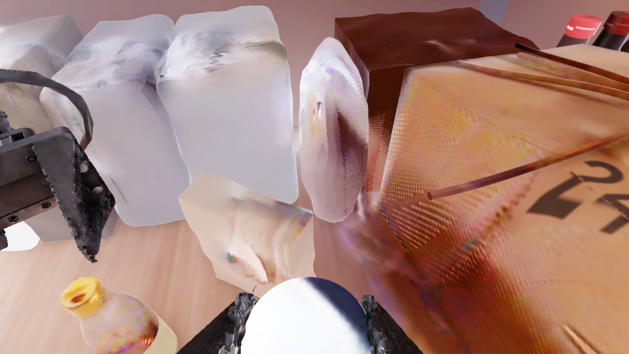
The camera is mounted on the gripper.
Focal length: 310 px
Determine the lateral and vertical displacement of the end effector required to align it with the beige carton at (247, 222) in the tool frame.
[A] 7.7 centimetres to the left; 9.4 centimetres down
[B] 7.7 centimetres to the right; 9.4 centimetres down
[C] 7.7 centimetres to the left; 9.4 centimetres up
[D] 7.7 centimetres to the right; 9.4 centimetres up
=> A
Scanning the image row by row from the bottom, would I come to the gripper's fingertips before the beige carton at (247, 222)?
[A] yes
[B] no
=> A
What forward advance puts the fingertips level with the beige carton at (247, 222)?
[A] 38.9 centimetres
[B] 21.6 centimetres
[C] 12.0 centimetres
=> B
